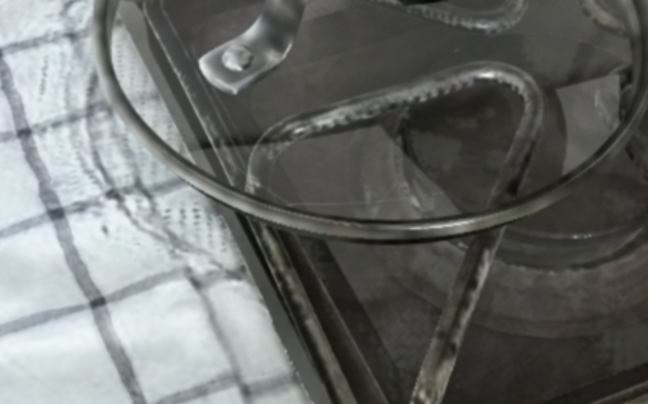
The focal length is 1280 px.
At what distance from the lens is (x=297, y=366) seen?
36.2cm

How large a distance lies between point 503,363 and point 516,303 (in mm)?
21

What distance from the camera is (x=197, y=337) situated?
0.357m

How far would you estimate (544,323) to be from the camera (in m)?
0.400

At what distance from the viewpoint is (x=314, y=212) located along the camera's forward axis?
13.11 inches

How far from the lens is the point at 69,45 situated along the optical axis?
428mm

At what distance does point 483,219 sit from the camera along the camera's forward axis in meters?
0.334

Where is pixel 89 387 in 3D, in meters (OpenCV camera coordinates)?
(-0.063, 0.050, 0.347)

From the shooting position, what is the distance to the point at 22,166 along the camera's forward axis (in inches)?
15.56

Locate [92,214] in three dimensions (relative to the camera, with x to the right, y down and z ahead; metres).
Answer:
(-0.069, 0.004, 0.383)

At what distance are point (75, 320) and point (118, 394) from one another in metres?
0.025

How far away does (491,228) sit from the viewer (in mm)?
346

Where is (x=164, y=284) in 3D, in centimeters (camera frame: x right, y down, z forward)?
(-4.5, 2.3, 36.4)

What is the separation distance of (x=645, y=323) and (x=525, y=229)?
50 millimetres

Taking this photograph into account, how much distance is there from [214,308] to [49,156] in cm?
7.9

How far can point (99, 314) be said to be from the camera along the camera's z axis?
0.357 m

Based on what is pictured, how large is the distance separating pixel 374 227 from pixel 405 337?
0.075m
